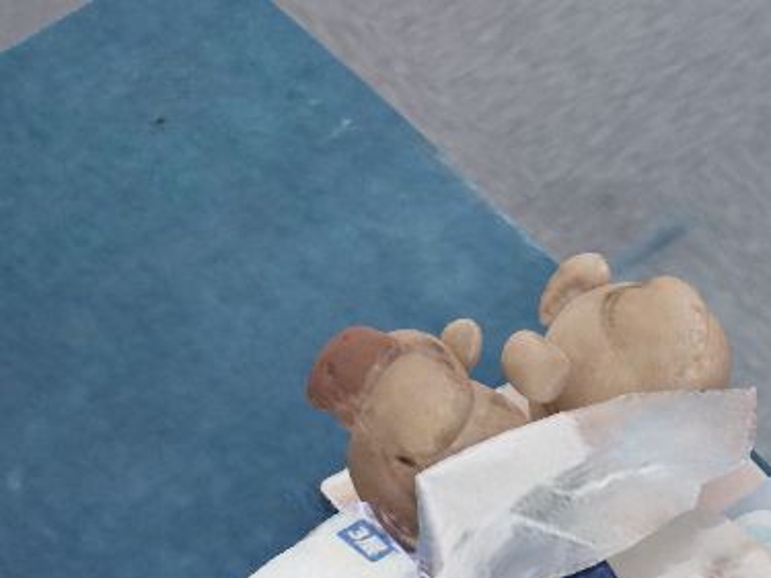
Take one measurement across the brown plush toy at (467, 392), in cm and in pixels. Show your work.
True size ≈ 22.2 cm
Opposite edges: (347, 451), (688, 284)
Apparent size = √((688 − 347)² + (451 − 284)²) = 380 px
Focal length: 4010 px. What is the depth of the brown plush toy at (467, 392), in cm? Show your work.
Distance from the camera = focal length × true size ÷ apparent size = 4010 × 22.2 ÷ 380 = 234.3 cm
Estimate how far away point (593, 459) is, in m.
2.279
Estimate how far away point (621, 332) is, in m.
2.334
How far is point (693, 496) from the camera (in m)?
2.276
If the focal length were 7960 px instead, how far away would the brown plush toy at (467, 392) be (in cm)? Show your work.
Distance from the camera = focal length × true size ÷ apparent size = 7960 × 22.2 ÷ 380 = 465.0 cm
